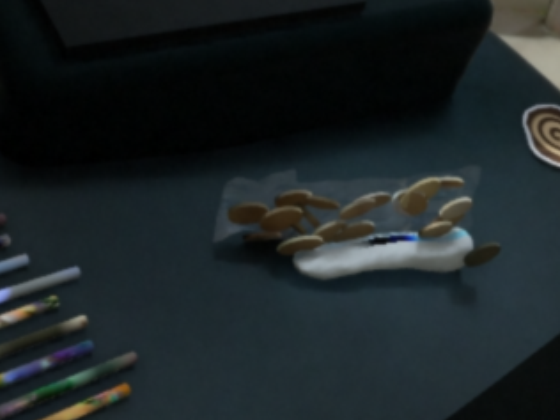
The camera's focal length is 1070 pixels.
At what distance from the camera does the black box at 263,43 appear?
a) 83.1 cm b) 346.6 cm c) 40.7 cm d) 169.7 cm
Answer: a) 83.1 cm
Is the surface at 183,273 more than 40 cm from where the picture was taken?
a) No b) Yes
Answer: b) Yes
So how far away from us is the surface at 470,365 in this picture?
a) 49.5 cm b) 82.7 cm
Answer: b) 82.7 cm
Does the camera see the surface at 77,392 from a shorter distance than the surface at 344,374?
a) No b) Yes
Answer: b) Yes
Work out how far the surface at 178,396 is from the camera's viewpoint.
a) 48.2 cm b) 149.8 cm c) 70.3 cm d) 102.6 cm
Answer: c) 70.3 cm
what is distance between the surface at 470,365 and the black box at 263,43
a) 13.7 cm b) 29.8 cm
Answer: b) 29.8 cm
